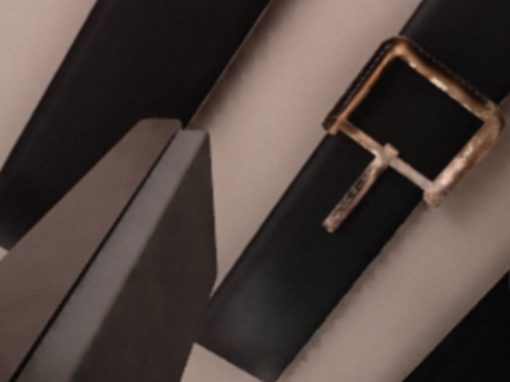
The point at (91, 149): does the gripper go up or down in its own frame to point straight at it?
To aim directly at the point at (91, 149), the end effector must shift, in its own frame, down.

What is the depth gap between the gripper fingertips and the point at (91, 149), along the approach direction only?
4.6 centimetres forward.

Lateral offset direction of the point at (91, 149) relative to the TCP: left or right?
Confirmed: left.

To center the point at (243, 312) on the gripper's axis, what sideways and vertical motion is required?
The gripper should go 2.2 centimetres left and 4.2 centimetres down.

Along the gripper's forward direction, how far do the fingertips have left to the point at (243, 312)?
The point at (243, 312): 4.7 centimetres.

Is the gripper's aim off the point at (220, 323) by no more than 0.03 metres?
No

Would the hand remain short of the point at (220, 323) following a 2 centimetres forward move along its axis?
Yes

